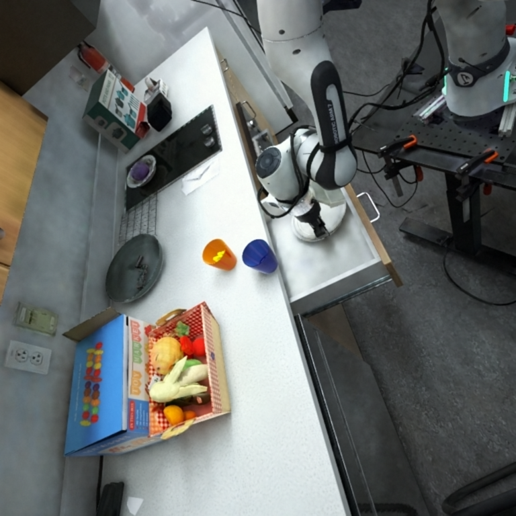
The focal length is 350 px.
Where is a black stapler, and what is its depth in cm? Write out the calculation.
Pixel: (109, 504)
Endpoints: (100, 497), (122, 500)
Size in pixels = sqrt((122 - 100)**2 + (500 - 497)**2) = 22 px
Actual size ~ 5.2 cm
Depth = focal length * actual size / size in pixels = 350 * 5.2 / 22 = 82.7 cm
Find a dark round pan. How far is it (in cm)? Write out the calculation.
Pixel: (128, 254)
Endpoints: (113, 300), (155, 237)
Size in pixels = sqrt((155 - 113)**2 + (300 - 237)**2) = 76 px
Actual size ~ 25.7 cm
Depth = focal length * actual size / size in pixels = 350 * 25.7 / 76 = 118.4 cm
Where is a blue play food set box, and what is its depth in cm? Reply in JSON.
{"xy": [119, 412], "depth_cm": 76.0}
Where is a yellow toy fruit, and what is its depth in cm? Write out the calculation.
Pixel: (171, 349)
Endpoints: (156, 370), (185, 324)
Size in pixels = sqrt((185 - 156)**2 + (370 - 324)**2) = 54 px
Actual size ~ 12.9 cm
Depth = focal length * actual size / size in pixels = 350 * 12.9 / 54 = 83.6 cm
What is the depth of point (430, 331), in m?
1.482
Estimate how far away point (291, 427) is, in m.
0.734
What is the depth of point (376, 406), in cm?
120.3
